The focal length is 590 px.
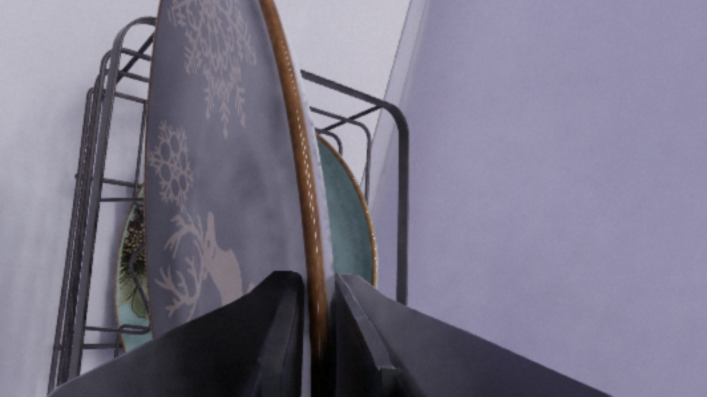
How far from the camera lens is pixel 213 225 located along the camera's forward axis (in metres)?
0.234

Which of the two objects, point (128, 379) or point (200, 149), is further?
point (200, 149)

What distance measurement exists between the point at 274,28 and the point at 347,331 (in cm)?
6.0

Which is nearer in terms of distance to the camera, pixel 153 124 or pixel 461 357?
pixel 461 357

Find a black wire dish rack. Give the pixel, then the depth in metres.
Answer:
[100,96], 0.334 metres

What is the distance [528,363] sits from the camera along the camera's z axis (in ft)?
0.250

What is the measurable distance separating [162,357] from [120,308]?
35.9 centimetres

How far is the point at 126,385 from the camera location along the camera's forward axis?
62mm

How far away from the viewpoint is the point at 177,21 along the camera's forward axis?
0.747ft

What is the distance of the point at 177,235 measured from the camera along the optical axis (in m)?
0.276

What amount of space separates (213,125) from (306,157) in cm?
12.2

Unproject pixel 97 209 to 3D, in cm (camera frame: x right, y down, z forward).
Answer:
(-13.0, 0.6, 29.3)

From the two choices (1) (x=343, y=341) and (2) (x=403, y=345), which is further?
(1) (x=343, y=341)

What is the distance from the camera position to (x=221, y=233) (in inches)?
8.89

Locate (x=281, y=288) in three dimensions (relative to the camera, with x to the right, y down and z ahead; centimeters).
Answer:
(-1.4, 1.7, 11.1)

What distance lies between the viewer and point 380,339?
8.6 centimetres

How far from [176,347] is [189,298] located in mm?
198

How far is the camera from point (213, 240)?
0.235 meters
